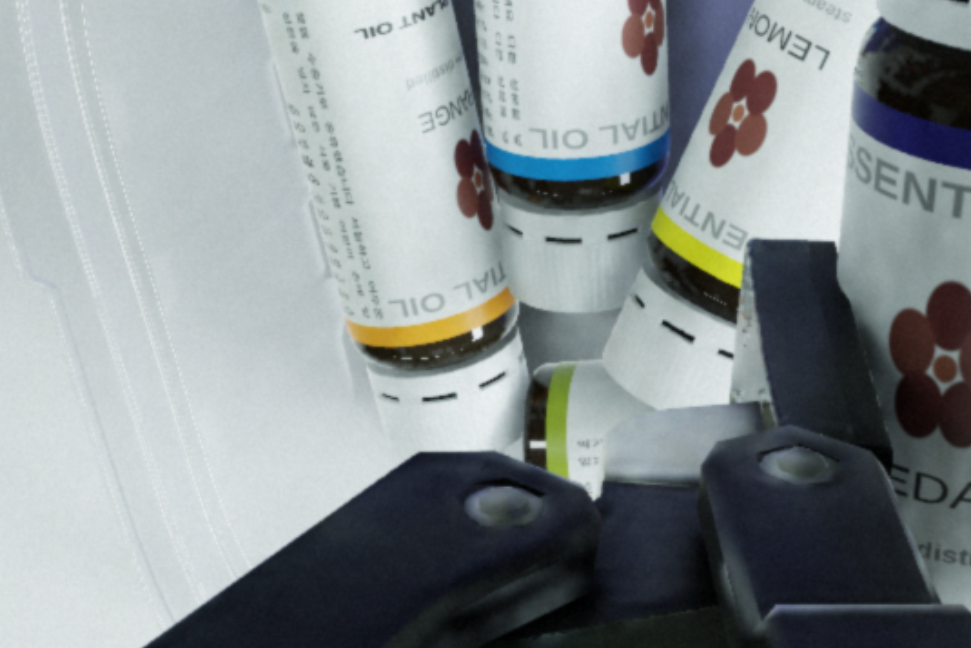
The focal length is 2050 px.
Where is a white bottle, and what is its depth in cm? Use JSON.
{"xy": [387, 57], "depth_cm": 25.4}
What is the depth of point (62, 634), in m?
0.339
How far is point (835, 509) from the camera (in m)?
0.123
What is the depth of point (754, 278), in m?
0.160
